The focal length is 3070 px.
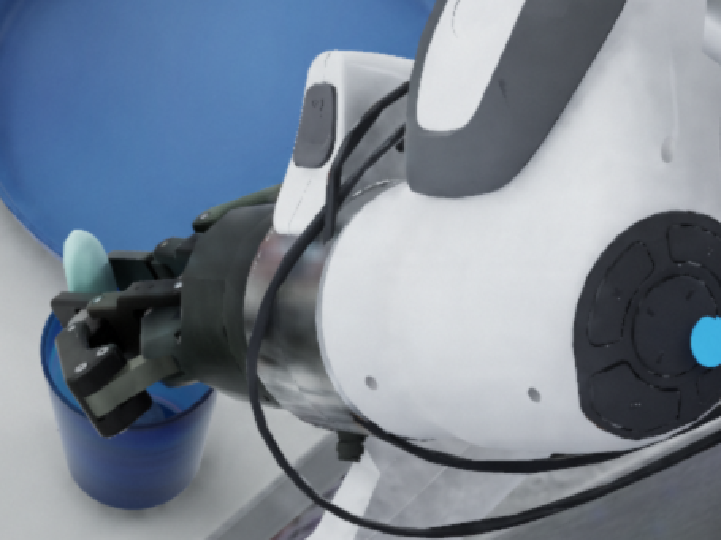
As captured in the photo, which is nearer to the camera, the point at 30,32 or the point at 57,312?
the point at 57,312

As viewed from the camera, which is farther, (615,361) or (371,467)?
(371,467)

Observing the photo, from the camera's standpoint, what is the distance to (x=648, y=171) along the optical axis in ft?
3.065

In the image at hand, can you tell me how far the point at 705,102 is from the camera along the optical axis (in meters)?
0.961

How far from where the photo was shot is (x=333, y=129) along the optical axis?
103.9 cm

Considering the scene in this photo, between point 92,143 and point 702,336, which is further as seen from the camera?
point 92,143

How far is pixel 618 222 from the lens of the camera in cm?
91.8

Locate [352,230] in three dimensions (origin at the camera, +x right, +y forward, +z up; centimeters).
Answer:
(-0.3, 101.3, 1.3)

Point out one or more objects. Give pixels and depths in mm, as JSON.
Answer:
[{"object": "fork", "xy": [86, 263], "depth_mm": 1205}]

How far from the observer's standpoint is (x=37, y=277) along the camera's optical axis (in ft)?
4.417

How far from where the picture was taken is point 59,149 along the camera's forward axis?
1380mm

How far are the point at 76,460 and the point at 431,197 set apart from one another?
0.323m

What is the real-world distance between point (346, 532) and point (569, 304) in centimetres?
19.1

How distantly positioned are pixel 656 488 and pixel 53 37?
34.9cm

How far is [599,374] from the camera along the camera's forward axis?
3.019 feet

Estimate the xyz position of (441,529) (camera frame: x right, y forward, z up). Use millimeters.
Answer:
(28, 1069, -91)

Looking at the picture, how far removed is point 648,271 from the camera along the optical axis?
3.015ft

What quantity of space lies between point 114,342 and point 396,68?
0.602ft
